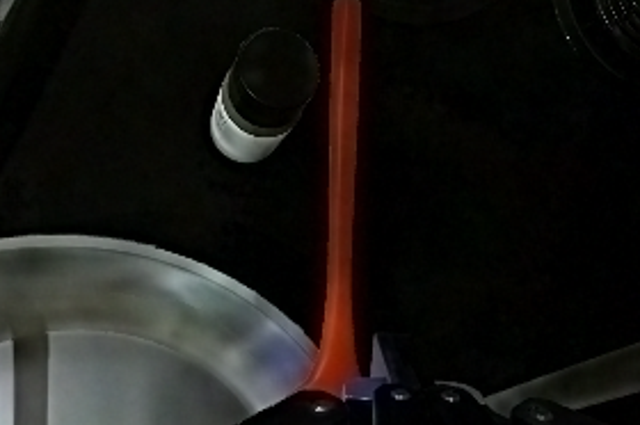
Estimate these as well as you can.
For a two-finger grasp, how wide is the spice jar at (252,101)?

My estimate is 43mm.

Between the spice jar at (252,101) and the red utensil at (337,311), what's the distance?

Approximately 107mm.

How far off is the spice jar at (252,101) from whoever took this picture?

I'd say 243mm.

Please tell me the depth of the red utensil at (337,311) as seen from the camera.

268mm from the camera.

